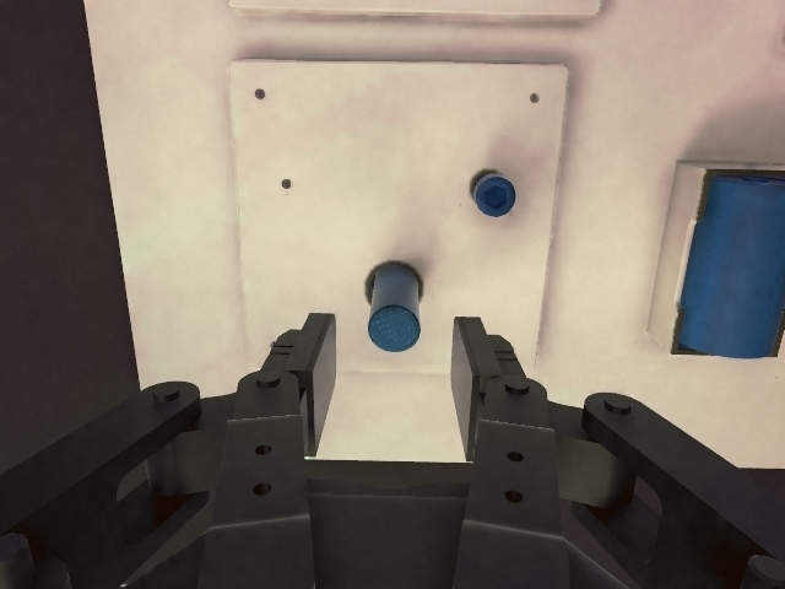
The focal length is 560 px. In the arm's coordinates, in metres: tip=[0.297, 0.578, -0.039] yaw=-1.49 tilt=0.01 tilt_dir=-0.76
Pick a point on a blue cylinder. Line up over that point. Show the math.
Blue cylinder: pixel (388, 303)
Spot straight below the gripper: (394, 332)
Error right in the image ≈ -0.001 m
Error up in the image ≈ 0.008 m
Image right, in the arm's axes = (cos(yaw), sin(yaw)) = (cos(-1.49), sin(-1.49)) = (0.081, -0.997)
Image up, in the arm's axes = (-sin(yaw), cos(yaw)) = (0.997, 0.081)
Move = error right · image right + error up · image up = -0.001 · (0.081, -0.997) + 0.008 · (0.997, 0.081) = (0.008, 0.002) m
Target = tip + move = (0.297, 0.578) + (0.008, 0.002) = (0.305, 0.580) m
Length of the move = √(0.008² + 0.002²) = 0.008 m
Lined up before the move (within 0.02 m)? 0.008 < 0.02, so yes
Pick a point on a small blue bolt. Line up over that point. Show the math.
Small blue bolt: pixel (496, 190)
Spot straight below the gripper: (394, 332)
Error right in the image ≈ 0.032 m
Error up in the image ≈ 0.039 m
Image right, in the arm's axes = (cos(yaw), sin(yaw)) = (cos(-1.49), sin(-1.49)) = (0.081, -0.997)
Image up, in the arm's axes = (-sin(yaw), cos(yaw)) = (0.997, 0.081)
Move = error right · image right + error up · image up = 0.032 · (0.081, -0.997) + 0.039 · (0.997, 0.081) = (0.041, -0.029) m
Target = tip + move = (0.297, 0.578) + (0.041, -0.029) = (0.338, 0.549) m
Length of the move = √(0.041² + (-0.029)²) = 0.050 m
Lined up before the move (within 0.02 m)? 0.050 ≥ 0.02, so no
